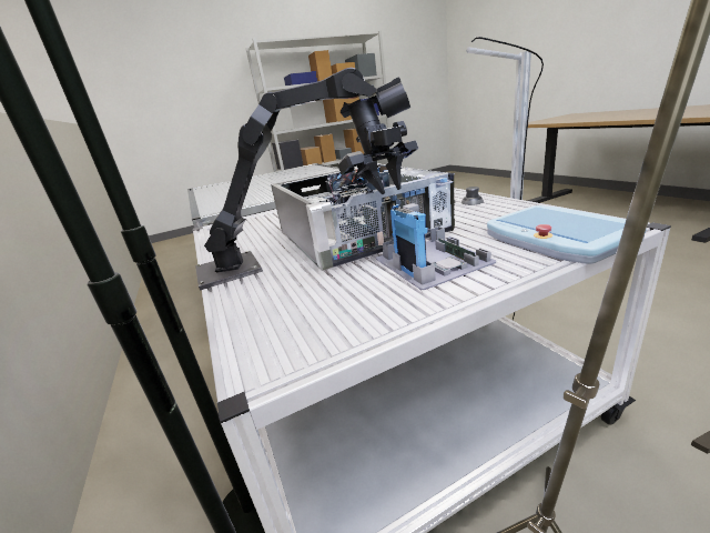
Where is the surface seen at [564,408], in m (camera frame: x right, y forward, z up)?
(0.615, 1.012, -0.416)

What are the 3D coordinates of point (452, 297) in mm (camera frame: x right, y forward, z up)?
(199, 705, -62)

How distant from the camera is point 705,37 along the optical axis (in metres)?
0.33

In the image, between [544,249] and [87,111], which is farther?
[544,249]

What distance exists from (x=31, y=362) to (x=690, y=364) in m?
2.29

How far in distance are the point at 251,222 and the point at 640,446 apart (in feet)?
5.05

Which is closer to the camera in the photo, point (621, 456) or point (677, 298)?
point (621, 456)

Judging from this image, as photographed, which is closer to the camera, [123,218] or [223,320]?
[123,218]

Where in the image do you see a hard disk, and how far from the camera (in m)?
(414, 250), 0.739 m

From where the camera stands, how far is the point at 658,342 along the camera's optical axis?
4.619 ft

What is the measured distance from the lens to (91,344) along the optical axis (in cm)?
156.7

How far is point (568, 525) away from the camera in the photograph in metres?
0.87

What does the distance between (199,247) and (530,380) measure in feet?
4.01

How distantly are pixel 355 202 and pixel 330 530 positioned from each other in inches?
30.66

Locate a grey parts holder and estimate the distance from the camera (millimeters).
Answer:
[432,278], 742 millimeters

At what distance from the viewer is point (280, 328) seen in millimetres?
670

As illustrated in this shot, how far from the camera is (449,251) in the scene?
2.827 feet

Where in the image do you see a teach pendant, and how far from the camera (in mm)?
[598,233], 774 mm

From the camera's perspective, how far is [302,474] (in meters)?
0.94

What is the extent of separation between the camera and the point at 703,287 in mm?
1709
